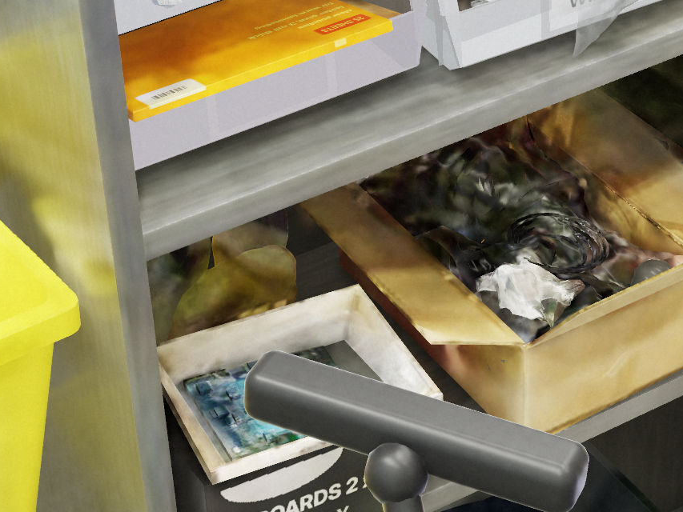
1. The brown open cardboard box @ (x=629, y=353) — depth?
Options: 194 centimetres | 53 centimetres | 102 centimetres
194 centimetres
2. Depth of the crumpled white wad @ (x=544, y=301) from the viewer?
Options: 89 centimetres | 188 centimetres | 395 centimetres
188 centimetres
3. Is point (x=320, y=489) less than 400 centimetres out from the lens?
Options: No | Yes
Yes
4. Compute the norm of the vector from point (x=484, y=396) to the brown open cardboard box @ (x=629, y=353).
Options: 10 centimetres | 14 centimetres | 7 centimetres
14 centimetres
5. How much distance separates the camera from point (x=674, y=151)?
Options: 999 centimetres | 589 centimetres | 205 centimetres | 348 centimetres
205 centimetres
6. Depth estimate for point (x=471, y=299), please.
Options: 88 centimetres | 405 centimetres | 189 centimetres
189 centimetres
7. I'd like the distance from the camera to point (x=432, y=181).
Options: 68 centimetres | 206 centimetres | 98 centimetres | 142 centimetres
206 centimetres
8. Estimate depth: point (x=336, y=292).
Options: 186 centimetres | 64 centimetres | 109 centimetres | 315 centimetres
186 centimetres
